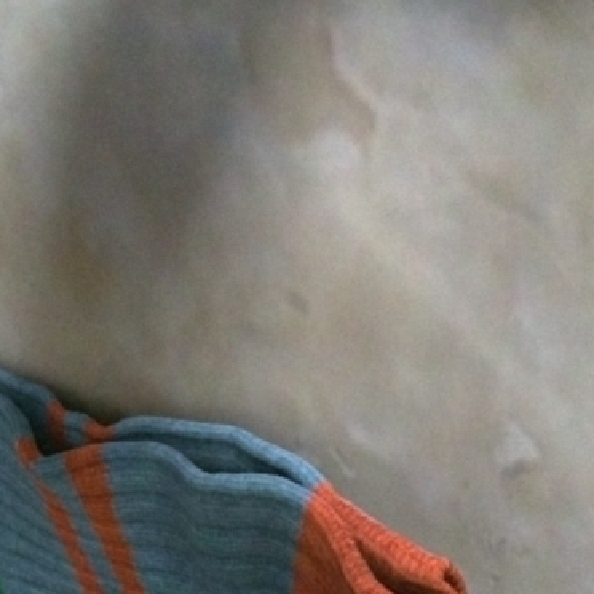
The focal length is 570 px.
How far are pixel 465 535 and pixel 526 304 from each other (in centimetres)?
6.8

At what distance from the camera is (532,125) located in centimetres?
13.0

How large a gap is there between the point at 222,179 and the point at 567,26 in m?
0.099

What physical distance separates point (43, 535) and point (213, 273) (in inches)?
3.90

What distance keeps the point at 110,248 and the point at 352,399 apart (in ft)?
0.261

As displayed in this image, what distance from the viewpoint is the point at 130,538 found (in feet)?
0.466

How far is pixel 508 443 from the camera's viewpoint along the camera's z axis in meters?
0.141

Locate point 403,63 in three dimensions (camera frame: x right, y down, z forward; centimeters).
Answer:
(2.5, -6.0, 13.5)

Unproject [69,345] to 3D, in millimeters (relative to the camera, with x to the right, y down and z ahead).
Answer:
(-69, 14, 164)

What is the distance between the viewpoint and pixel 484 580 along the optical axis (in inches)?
5.78

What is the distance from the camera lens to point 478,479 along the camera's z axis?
0.471 feet

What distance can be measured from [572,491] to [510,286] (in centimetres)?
6.2

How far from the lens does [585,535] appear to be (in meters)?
0.139

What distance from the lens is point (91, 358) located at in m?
0.162

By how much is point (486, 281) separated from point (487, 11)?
0.071 meters

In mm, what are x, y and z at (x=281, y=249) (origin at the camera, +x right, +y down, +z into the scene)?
(-4, -12, 147)

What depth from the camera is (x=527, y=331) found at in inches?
5.36

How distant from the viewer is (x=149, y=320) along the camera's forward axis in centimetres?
15.7
